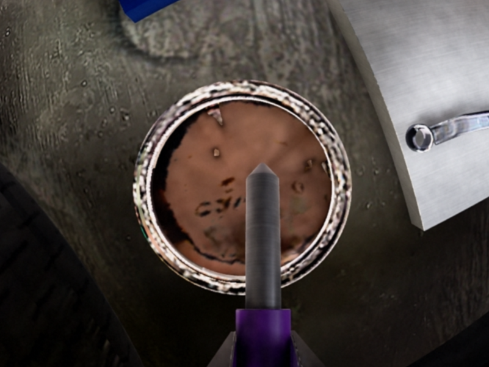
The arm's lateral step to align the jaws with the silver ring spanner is 17 centimeters right.
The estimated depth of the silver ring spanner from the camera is 18 centimeters.
